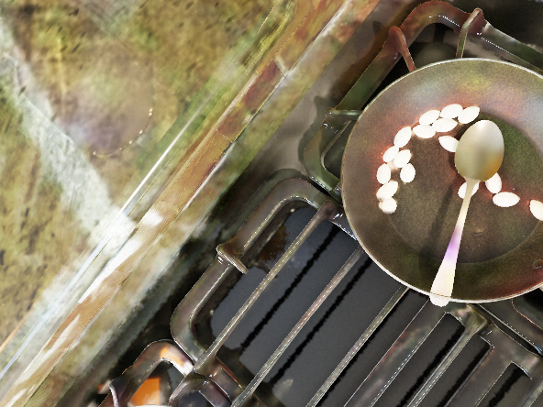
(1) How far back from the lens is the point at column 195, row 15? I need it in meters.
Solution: 0.414
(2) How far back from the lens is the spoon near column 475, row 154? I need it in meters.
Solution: 0.428
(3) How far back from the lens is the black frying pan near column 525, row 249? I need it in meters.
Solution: 0.403
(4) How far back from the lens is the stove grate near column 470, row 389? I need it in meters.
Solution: 0.425
